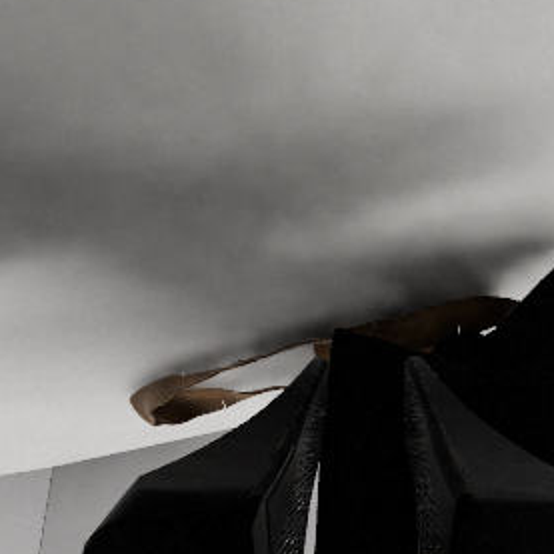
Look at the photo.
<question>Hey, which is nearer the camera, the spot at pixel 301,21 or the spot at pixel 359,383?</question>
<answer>spot at pixel 301,21</answer>
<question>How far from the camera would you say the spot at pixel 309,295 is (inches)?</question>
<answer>5.0</answer>
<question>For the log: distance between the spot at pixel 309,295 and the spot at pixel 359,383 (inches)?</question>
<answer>1.5</answer>
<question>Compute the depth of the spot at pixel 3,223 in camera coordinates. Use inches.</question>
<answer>3.2</answer>
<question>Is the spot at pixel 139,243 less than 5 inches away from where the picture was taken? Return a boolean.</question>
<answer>true</answer>
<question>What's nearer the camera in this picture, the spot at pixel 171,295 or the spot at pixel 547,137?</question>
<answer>spot at pixel 547,137</answer>
